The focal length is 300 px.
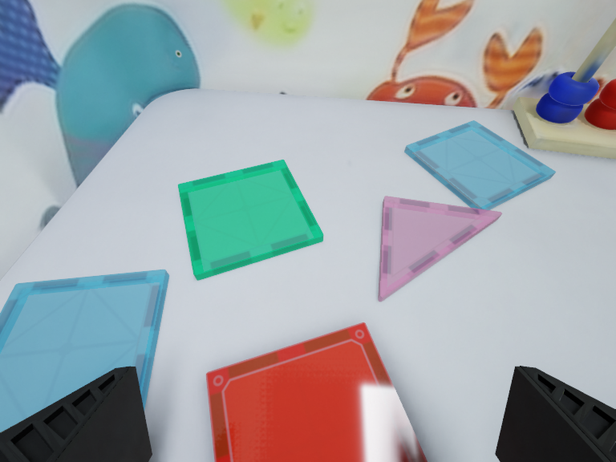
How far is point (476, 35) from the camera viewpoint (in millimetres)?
236

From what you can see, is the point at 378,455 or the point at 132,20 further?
the point at 132,20

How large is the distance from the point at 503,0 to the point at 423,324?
239 millimetres

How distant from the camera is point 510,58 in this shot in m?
0.244

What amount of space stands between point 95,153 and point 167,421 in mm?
220

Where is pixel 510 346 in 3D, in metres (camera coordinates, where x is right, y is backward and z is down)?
(0.096, -0.142, 0.055)

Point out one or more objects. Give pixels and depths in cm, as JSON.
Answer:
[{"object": "pink triangle tile", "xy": [411, 241], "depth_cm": 17.3}, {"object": "blue bead", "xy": [543, 108], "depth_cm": 23.9}, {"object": "red bead", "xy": [595, 115], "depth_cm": 23.3}]

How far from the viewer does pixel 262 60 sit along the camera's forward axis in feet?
0.896

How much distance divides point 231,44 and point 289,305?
0.239 meters

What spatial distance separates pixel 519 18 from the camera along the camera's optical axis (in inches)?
8.75

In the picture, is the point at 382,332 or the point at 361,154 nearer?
the point at 382,332

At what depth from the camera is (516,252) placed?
0.175 metres

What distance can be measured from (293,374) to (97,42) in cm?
26.5

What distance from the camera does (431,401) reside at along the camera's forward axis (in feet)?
0.417

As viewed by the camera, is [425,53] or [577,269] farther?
[425,53]

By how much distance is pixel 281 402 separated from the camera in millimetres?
122

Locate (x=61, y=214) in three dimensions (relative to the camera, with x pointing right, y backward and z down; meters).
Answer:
(-0.157, -0.189, -0.010)

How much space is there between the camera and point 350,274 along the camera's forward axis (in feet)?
0.541
